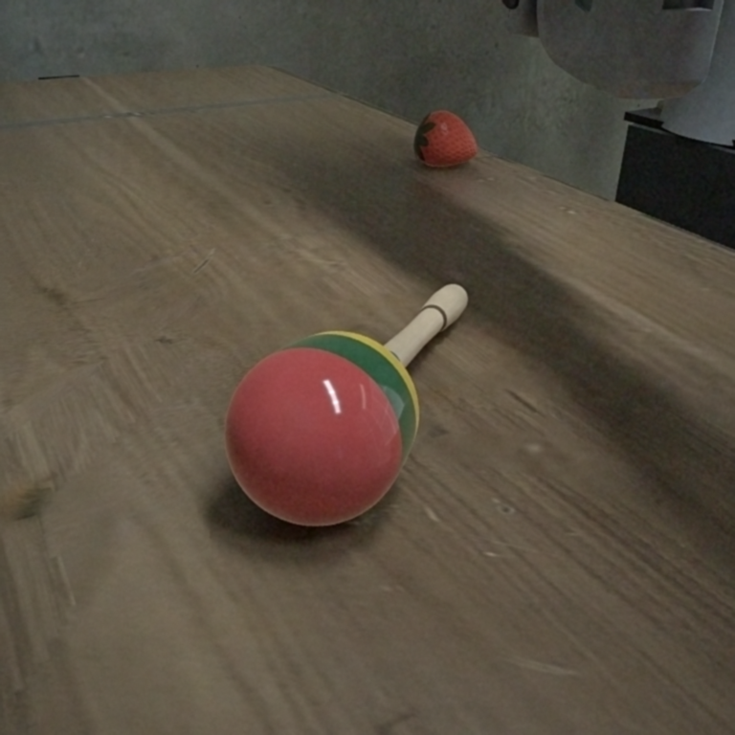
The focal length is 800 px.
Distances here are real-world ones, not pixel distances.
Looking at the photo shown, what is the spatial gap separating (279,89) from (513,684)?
0.773m

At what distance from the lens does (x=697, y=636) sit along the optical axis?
0.714 ft

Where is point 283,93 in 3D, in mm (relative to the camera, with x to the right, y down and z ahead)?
(-89, -290, 845)

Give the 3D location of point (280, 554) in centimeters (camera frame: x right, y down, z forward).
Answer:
(-2.6, 5.7, 24.2)

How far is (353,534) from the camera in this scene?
251 millimetres

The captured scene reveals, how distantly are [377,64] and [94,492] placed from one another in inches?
36.81

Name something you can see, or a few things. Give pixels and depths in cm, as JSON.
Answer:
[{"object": "colourful toy maraca", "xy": [318, 439], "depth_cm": 22.0}, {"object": "red strawberry", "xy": [443, 144], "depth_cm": 58.7}]

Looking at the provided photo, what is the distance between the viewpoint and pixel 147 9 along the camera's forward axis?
0.912 metres

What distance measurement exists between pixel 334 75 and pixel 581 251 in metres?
0.692

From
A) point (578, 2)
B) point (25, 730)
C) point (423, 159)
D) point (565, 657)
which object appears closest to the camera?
point (25, 730)

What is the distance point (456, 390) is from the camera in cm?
32.7

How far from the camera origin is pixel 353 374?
230 millimetres

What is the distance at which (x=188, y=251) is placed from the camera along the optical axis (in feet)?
1.489

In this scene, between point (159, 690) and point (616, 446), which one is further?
point (616, 446)

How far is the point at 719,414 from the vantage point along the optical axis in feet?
1.033

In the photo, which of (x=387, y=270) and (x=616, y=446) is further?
(x=387, y=270)

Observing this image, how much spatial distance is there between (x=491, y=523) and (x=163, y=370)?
15.7 cm

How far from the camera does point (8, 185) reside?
0.554m
